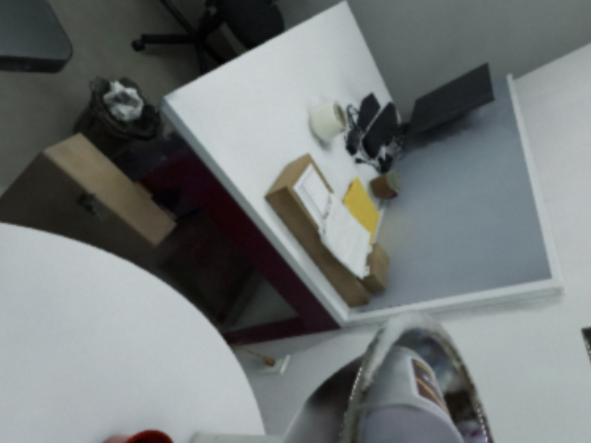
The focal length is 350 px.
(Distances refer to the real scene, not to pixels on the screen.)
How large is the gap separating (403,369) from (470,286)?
82.7cm

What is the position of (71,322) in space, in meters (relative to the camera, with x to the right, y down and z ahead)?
(-0.316, 0.154, 0.504)

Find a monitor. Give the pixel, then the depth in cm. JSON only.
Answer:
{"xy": [429, 109], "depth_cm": 181.0}

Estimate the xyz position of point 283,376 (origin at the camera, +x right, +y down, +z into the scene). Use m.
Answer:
(-0.029, 0.511, 1.057)

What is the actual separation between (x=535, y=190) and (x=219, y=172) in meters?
0.899

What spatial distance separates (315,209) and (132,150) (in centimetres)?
99.7

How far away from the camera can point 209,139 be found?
844mm

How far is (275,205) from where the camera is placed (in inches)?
36.29

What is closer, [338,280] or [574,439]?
[574,439]

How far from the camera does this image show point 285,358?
1.106 meters

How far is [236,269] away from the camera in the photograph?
5.835 feet

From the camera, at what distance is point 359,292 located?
1013mm

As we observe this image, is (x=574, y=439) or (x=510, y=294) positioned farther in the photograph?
(x=510, y=294)

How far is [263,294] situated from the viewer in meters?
1.604

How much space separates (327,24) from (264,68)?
0.707 m

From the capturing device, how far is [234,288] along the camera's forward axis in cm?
172.7

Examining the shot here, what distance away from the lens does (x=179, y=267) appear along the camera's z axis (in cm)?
153.6

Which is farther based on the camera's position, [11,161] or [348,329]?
[11,161]

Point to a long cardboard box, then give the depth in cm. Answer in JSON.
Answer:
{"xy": [307, 184], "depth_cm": 95.0}
